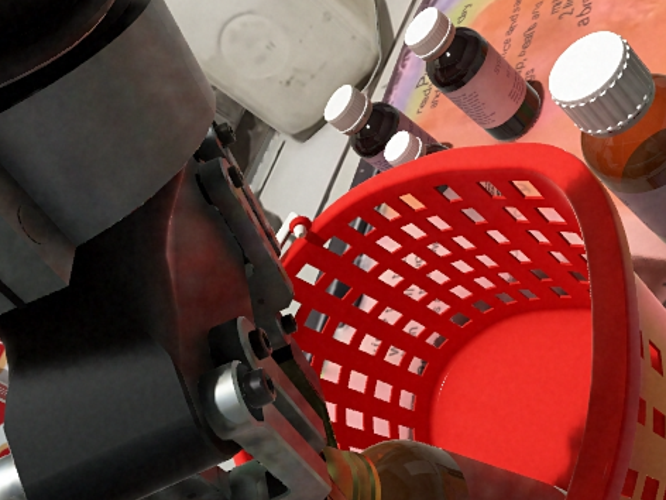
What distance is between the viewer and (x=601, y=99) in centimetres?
20.2

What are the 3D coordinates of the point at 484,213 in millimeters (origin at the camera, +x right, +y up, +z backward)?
(64, 15, -246)

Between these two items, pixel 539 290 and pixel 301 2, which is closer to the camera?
pixel 539 290

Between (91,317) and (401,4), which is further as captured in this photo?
(401,4)

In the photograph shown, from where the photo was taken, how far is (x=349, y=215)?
277 mm

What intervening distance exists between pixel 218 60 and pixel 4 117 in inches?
48.49

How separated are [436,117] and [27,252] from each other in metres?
0.437

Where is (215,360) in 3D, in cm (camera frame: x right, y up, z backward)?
(-1.8, -1.7, -9.4)

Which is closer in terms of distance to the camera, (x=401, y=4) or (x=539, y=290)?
(x=539, y=290)

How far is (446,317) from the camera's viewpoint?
1.076 ft

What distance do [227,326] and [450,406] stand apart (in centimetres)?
26.6

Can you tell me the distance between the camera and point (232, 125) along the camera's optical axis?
4.761ft

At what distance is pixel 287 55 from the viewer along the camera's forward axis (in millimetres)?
1205

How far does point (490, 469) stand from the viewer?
0.702 ft

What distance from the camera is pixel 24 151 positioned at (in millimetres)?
73

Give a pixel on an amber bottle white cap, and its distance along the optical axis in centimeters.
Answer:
(661, 154), 21.3 centimeters

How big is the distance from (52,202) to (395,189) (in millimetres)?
189

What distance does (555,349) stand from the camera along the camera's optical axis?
0.298m

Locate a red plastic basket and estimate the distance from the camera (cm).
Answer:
(614, 432), 13.4 cm
